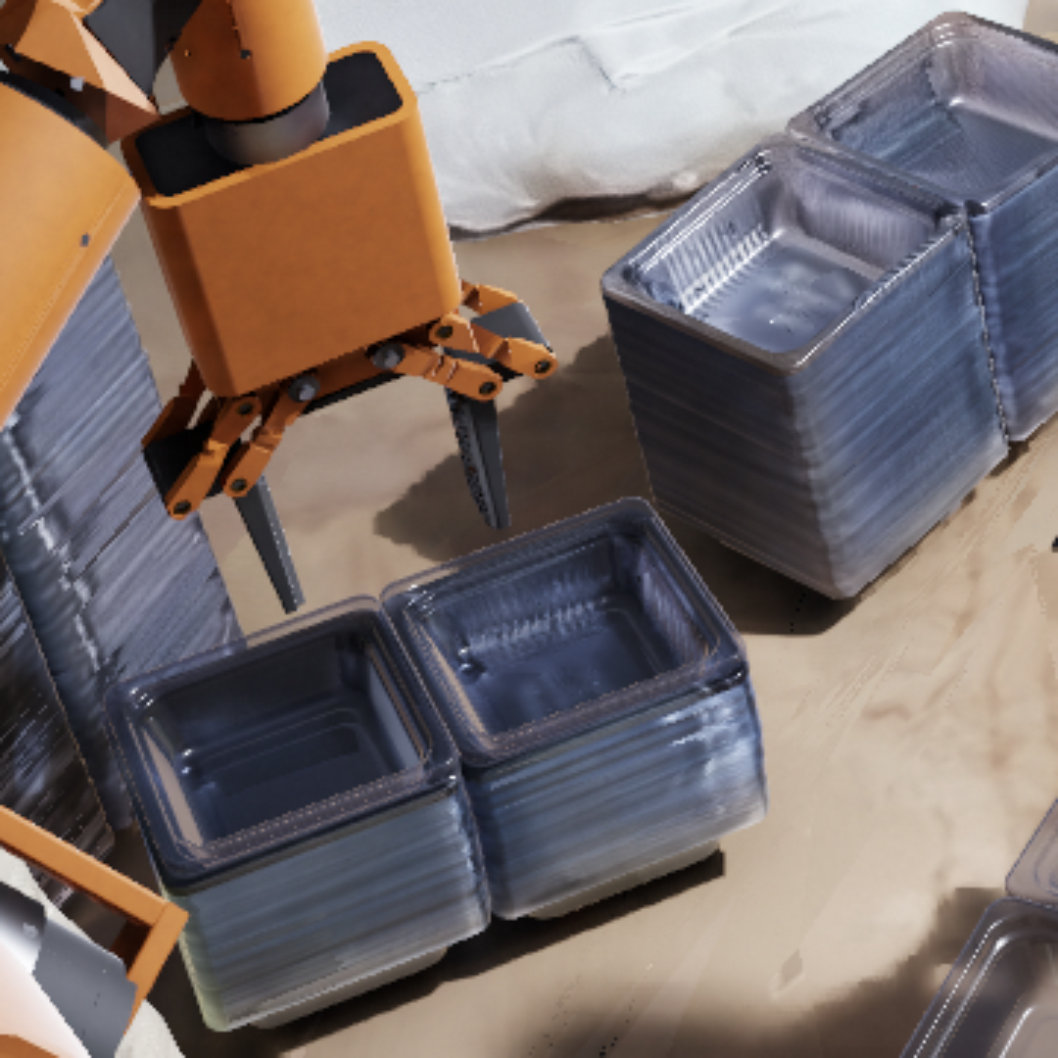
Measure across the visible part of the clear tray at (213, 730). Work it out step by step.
Actual size ≈ 20.8 cm
Opposite edges: (132, 784), (696, 573)
Apparent size = √((696 − 132)² + (784 − 573)²) = 602 px
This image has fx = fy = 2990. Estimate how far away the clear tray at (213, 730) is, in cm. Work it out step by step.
Depth = focal length × actual size / apparent size = 2990 × 20.8 / 602 = 103.3 cm
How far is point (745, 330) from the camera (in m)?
1.138
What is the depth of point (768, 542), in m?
1.143
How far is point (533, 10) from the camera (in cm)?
143.3
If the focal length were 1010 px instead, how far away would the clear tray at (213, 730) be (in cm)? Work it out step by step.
Depth = focal length × actual size / apparent size = 1010 × 20.8 / 602 = 34.9 cm
